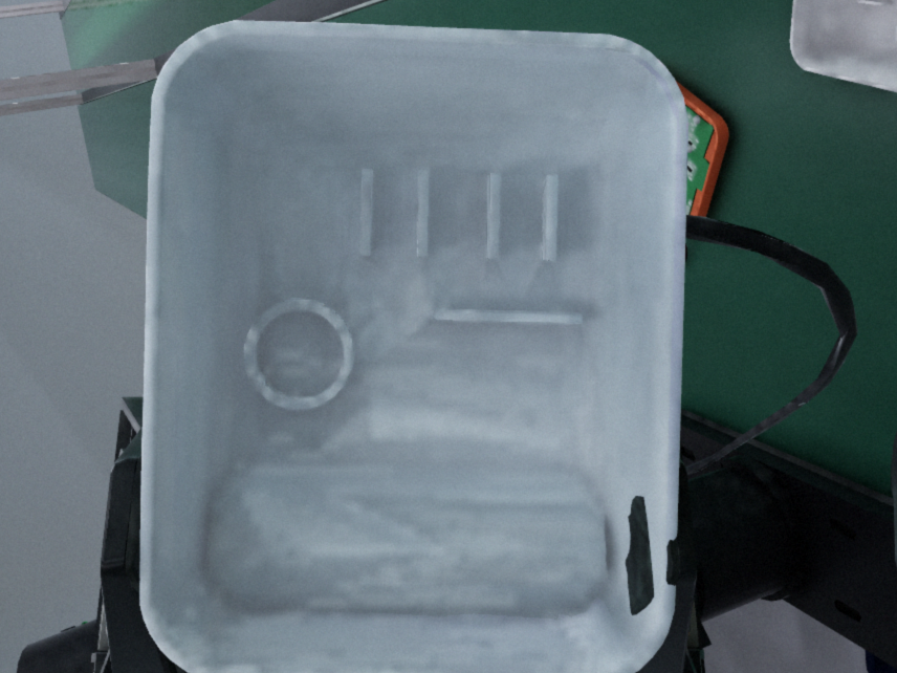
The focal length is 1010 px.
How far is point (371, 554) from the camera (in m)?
0.137
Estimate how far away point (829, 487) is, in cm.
45.3
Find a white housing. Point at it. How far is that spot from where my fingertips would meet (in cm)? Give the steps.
Where the fingertips would meet: at (340, 417), depth ~ 8.7 cm
White housing: at (376, 239), depth ~ 14.4 cm
Ahead = object depth - fingertip depth = 14.4 - 8.7 = 5.7 cm
Right of the fingertips ~ 0.0 cm
Down from the fingertips ~ -1.7 cm
Straight-line distance = sqrt(ahead**2 + right**2 + down**2) = sqrt(5.7**2 + 0.0**2 + (-1.7)**2) = 5.9 cm
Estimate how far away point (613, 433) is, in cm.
14.0
